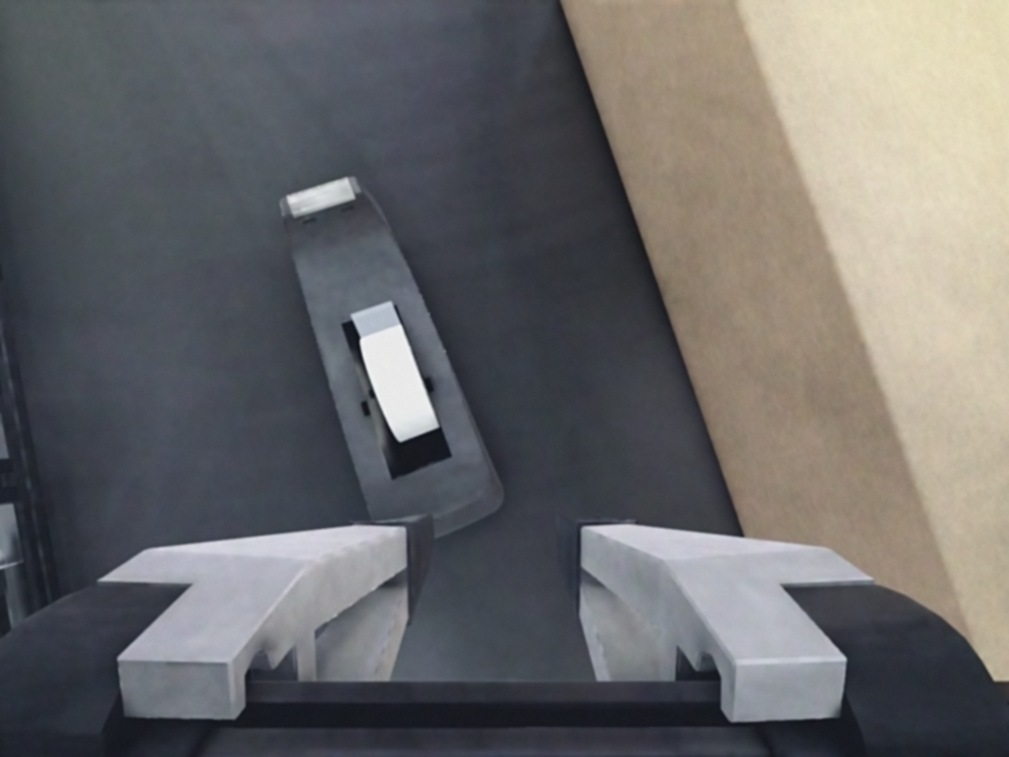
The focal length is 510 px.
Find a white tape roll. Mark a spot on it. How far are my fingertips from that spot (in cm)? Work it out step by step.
Where the fingertips would meet: pixel (495, 527), depth ≈ 14.0 cm
White tape roll: pixel (383, 330), depth ≈ 23.1 cm
Forward = object depth - fingertip depth = 23.1 - 14.0 = 9.1 cm
Right of the fingertips ≈ -5.2 cm
Down from the fingertips ≈ -6.3 cm
Total distance = √(forward² + right² + down²) = √(9.1² + (-5.2)² + (-6.3)²) = 12.2 cm
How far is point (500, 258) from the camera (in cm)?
28.7
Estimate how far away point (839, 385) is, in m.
0.182
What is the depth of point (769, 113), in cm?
17.6
